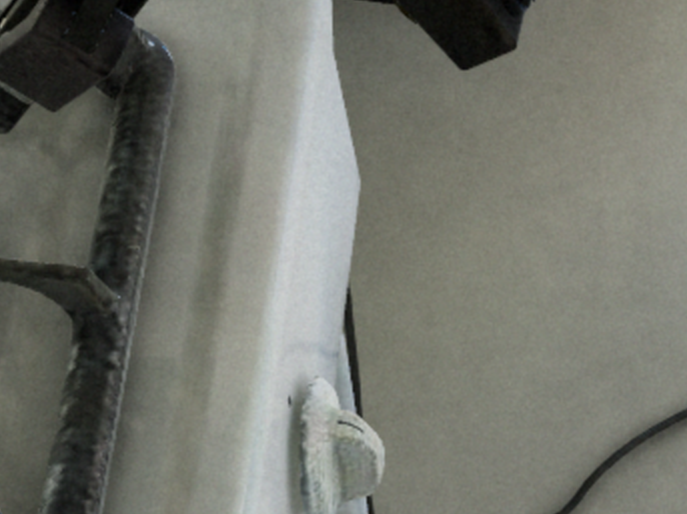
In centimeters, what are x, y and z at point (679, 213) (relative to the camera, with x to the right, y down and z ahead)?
(26.2, -3.4, 222.2)

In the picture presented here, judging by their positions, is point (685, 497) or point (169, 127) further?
point (685, 497)

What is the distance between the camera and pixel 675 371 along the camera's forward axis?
2.134 metres

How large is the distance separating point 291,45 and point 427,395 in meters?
1.036

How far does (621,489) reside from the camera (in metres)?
2.069

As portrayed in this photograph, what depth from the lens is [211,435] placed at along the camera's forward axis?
0.979m

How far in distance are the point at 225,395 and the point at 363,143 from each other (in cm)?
125.4

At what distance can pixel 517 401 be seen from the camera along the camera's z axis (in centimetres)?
210.5

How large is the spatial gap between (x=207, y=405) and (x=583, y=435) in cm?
113.2

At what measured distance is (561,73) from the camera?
2.295m

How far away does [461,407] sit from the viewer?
2.097m

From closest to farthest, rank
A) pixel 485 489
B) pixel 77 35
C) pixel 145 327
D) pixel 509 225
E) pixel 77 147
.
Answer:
pixel 77 35
pixel 145 327
pixel 77 147
pixel 485 489
pixel 509 225

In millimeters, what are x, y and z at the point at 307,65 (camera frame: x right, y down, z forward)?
(-14, -73, 1081)

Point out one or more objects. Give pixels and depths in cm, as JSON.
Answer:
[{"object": "stove knob", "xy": [355, 453], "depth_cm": 105.2}, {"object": "burner grate", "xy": [131, 171], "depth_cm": 103.9}]

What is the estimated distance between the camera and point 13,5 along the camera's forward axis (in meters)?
0.932

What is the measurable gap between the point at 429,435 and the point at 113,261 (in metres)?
1.083

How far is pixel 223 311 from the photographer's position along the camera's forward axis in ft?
3.311

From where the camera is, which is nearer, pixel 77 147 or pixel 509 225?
pixel 77 147
